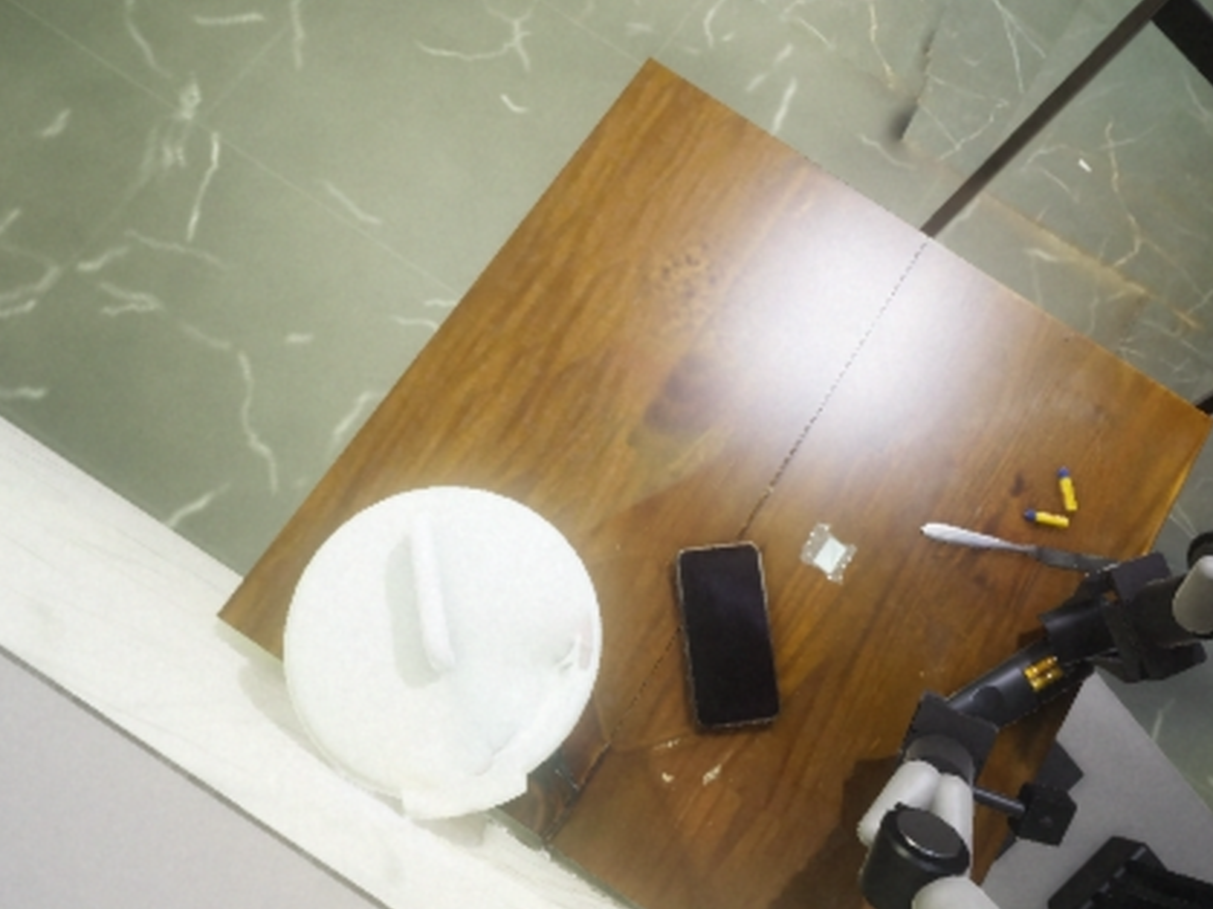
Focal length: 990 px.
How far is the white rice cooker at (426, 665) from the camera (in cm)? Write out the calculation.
Actual size ~ 22.1 cm
Opposite edges: (350, 778), (531, 512)
Size in the image = sqrt((531 - 350)**2 + (778 - 512)**2) = 322 px
Distance = focal length * actual size / size in the image = 990 * 22.1 / 322 = 67.9 cm
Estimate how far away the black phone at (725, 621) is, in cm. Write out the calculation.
Actual size ~ 16.7 cm
Opposite edges: (716, 544), (738, 723)
Size in the image = sqrt((738 - 716)**2 + (723 - 544)**2) = 180 px
Distance = focal length * actual size / size in the image = 990 * 16.7 / 180 = 91.8 cm
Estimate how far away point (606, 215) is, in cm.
104.4
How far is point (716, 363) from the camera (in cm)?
101.9
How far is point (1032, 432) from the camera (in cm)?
104.0
